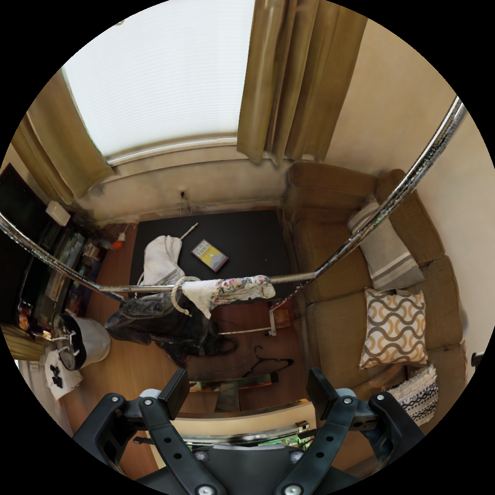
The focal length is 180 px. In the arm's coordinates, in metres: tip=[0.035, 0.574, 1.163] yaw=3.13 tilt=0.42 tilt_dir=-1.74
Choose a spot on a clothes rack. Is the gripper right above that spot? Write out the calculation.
Clothes rack: at (356, 240)
Spot straight below the gripper: (235, 336)
Offset right in the image ≈ 0.223 m
Offset up in the image ≈ 0.187 m
Image right, in the arm's axes = (cos(yaw), sin(yaw)) = (cos(3.13), sin(3.13)) = (-1.000, 0.012)
Image up, in the arm's axes = (-sin(yaw), cos(yaw)) = (-0.012, -1.000)
Move = offset right × image right + offset up × image up = 0.223 × (-1.000, 0.012) + 0.187 × (-0.012, -1.000) = (-0.225, -0.184) m
Goal = tip + move = (0.035, 0.574) + (-0.225, -0.184) = (-0.190, 0.390) m
Distance to move = √((-0.225)² + (-0.184)²) = 0.291 m
Lined up (within 0.02 m)? 0.291 ≥ 0.02, so no
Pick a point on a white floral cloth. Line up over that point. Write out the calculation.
White floral cloth: at (245, 288)
Spot straight below the gripper: (235, 336)
Offset right in the image ≈ 0.018 m
Offset up in the image ≈ 0.152 m
Image right, in the arm's axes = (cos(yaw), sin(yaw)) = (cos(3.13), sin(3.13)) = (-1.000, 0.012)
Image up, in the arm's axes = (-sin(yaw), cos(yaw)) = (-0.012, -1.000)
Move = offset right × image right + offset up × image up = 0.018 × (-1.000, 0.012) + 0.152 × (-0.012, -1.000) = (-0.020, -0.152) m
Goal = tip + move = (0.035, 0.574) + (-0.020, -0.152) = (0.015, 0.422) m
Distance to move = √((-0.020)² + (-0.152)²) = 0.153 m
Lined up before the move (within 0.02 m)? 0.153 ≥ 0.02, so no
